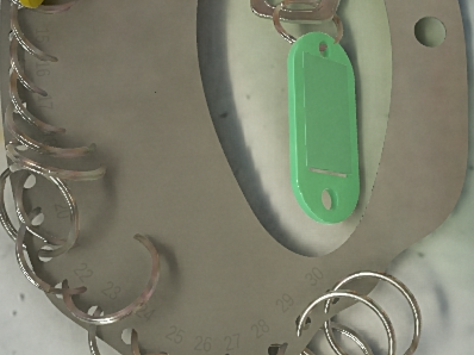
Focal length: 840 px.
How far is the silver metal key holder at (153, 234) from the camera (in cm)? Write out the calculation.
True span ≈ 11.9 cm
Edge pixels: (1, 107), (467, 105)
Span in the image = √((467 - 1)² + (107 - 105)²) = 466 px
Distance from the camera = focal length × true span / span in the image = 840 × 11.9 / 466 = 21.5 cm
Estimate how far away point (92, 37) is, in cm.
21.5
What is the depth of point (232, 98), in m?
0.224
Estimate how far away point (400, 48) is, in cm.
22.1
